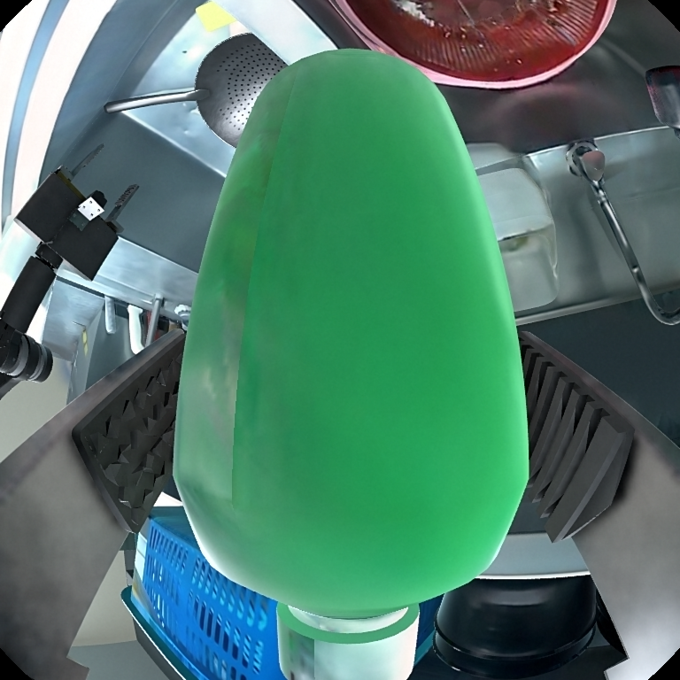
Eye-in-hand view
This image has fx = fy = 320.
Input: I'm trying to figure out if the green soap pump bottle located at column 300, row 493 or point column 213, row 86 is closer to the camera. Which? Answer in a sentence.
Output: For the green soap pump bottle located at column 300, row 493 versus point column 213, row 86, closer to the camera is the green soap pump bottle located at column 300, row 493.
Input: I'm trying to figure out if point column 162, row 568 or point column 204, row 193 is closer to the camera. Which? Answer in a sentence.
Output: For point column 162, row 568 versus point column 204, row 193, closer to the camera is point column 162, row 568.
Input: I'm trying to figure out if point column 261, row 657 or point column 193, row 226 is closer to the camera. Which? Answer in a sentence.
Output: For point column 261, row 657 versus point column 193, row 226, closer to the camera is point column 261, row 657.
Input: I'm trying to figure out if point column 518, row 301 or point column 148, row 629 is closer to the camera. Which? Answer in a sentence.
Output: For point column 518, row 301 versus point column 148, row 629, closer to the camera is point column 148, row 629.
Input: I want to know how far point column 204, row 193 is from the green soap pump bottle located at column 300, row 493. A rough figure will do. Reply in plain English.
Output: Straight-line distance, point column 204, row 193 to the green soap pump bottle located at column 300, row 493: 32 inches.
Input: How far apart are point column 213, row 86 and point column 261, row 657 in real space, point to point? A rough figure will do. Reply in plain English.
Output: Straight-line distance, point column 213, row 86 to point column 261, row 657: 34 inches.
